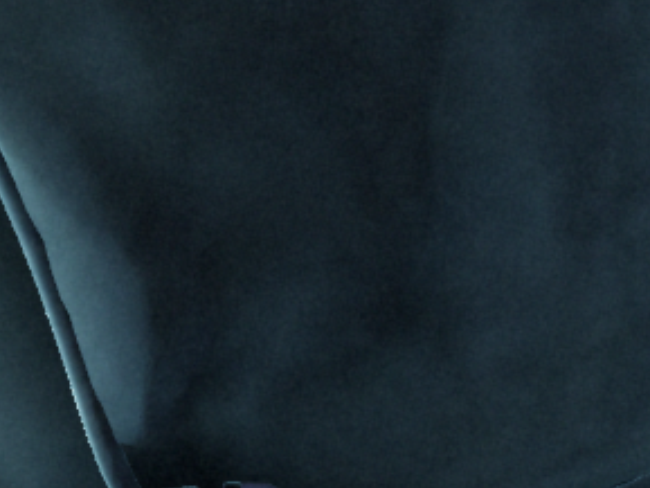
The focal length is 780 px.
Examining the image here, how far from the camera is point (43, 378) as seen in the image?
0.379ft

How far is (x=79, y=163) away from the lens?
53 millimetres

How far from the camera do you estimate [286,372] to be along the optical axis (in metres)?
0.091

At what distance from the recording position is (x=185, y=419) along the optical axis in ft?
0.291

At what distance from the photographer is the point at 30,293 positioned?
0.368ft

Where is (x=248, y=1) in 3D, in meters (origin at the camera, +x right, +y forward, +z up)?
(-0.005, 0.053, 0.016)

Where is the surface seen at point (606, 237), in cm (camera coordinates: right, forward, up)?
(3.0, 9.3, 0.0)

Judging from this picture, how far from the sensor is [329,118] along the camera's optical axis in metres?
0.064

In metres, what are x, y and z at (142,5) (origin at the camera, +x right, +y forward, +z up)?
(-0.011, 0.049, 0.015)

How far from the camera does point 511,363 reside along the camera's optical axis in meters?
0.100

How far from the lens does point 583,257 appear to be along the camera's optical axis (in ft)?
0.305

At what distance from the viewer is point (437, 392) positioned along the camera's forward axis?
0.333 ft

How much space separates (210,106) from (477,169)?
0.106 ft
